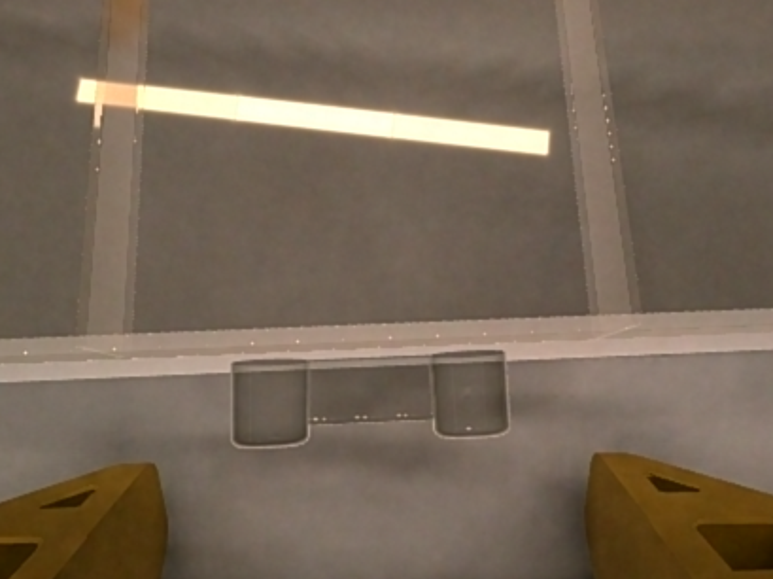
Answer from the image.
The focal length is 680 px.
Query: What planar nudge makes the fingers point straight at point (416, 428) in m?
Result: right: 0.006, up: 0.001
Query: How far is point (416, 428) in front of your fingers, counting only the gripper's forward direction in m? Just the number.
Result: 0.009
Query: Which way and how far, on each of its three axes, should the hand travel to reach point (741, 394) in m?
Result: right: 0.056, up: 0.004, forward: 0.012
